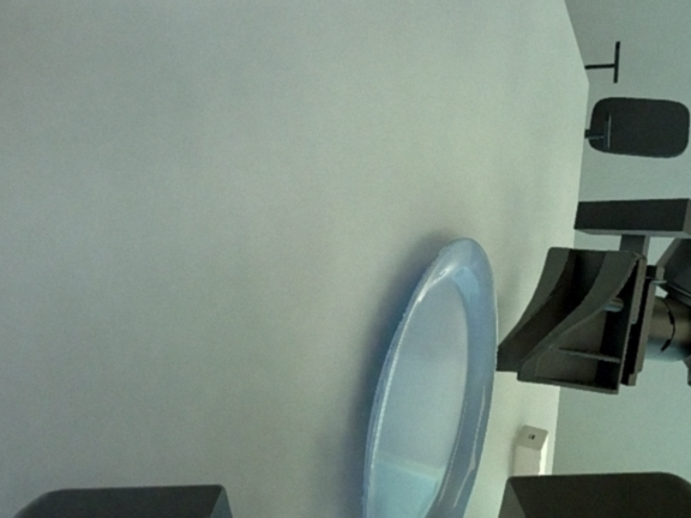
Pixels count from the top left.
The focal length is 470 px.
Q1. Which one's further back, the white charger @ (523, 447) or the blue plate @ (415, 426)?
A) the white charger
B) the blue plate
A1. A)

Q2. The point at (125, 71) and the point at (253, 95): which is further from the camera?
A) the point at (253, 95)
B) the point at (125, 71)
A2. A)

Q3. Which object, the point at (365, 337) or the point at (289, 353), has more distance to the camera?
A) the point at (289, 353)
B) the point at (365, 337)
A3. B)

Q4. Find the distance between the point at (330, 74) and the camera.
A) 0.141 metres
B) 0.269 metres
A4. A)

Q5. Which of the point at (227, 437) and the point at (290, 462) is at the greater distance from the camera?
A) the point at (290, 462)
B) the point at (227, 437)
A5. A)

